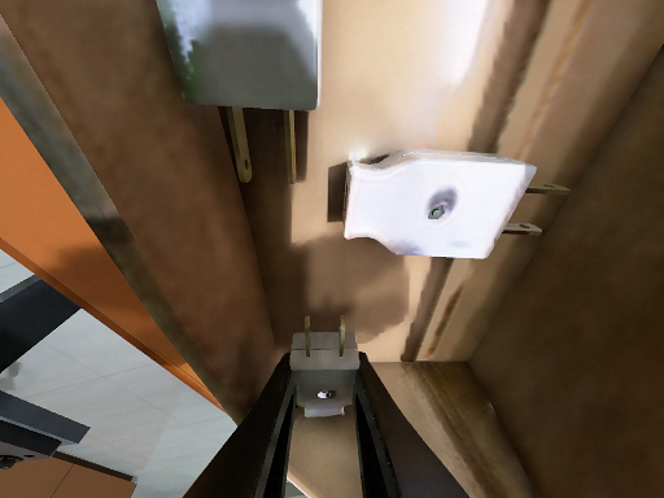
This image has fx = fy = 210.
distant one of the gray spare plug near column 322, row 341, the white plug near column 406, row 151 - The gray spare plug
more distant of pixel column 350, row 358 / pixel column 448, row 135 - Pixel column 350, row 358
pixel column 122, row 23 depth - 3 centimetres
farther from viewpoint pixel column 56, row 237 vs pixel column 173, row 353 - Pixel column 173, row 353
far object pixel column 527, row 197 vs pixel column 21, row 328 - Pixel column 21, row 328
line length the white plug near column 406, row 151 to the gray spare plug near column 322, row 341 - 8 centimetres
pixel column 122, row 23 to pixel column 350, row 358 straight line - 10 centimetres
